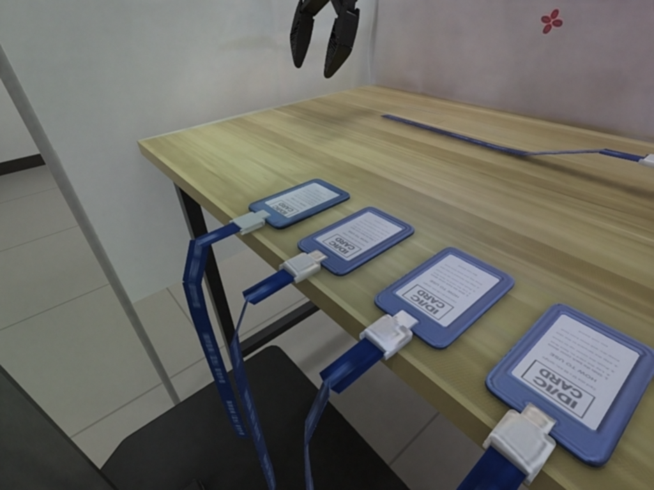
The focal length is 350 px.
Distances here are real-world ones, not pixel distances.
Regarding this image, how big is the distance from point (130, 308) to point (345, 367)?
0.704 m

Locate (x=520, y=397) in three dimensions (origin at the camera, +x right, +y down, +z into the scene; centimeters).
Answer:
(11.8, 9.3, 21.6)

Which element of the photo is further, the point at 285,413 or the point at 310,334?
the point at 310,334

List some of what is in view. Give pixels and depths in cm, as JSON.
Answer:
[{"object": "blue badge holder", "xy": [600, 372], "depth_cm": 22.8}, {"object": "blue lanyard", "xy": [193, 260], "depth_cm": 36.4}, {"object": "white clip", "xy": [244, 221], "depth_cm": 38.4}]

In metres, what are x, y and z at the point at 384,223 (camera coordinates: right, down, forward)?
(0.062, -0.023, 0.378)

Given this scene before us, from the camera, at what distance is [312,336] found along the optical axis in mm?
1193

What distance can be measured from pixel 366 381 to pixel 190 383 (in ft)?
1.731

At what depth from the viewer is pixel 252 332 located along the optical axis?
3.993 feet

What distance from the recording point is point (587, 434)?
0.197 m

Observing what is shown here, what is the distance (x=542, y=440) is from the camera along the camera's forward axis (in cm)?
19.3

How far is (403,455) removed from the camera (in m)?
0.884

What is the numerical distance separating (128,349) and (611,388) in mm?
1294

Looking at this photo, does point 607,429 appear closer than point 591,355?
Yes

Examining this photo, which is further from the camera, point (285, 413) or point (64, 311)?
point (64, 311)

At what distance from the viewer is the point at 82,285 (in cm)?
144.2

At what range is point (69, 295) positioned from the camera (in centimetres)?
139.8

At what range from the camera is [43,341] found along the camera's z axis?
121.3 cm

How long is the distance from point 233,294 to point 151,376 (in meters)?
0.395
